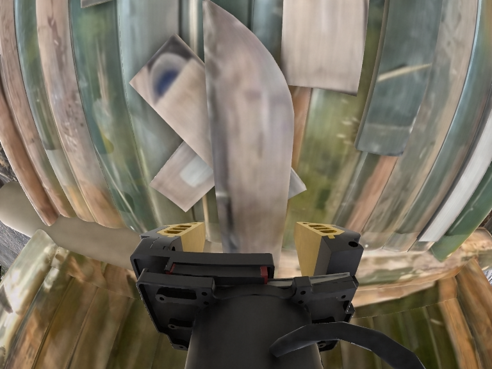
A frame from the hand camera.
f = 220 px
The vertical component of point (97, 269)'s offset from the gripper axis, in the wrist image, is 101 mm down.
Expressed in the hand's own frame, the displacement to point (154, 159) is 84 mm to the left, 56 mm up and 19 mm forward.
The TCP must translate sideways to align with point (415, 234), by 214 mm to the right.
Seen from the wrist camera, point (415, 234) sits off the gripper axis vertically, at 36 mm down.
Laterally, point (97, 269) lies away from the gripper tips by 216 mm to the left.
Along the gripper's pointing direction, point (415, 234) lies ahead of the fingertips by 25 mm.
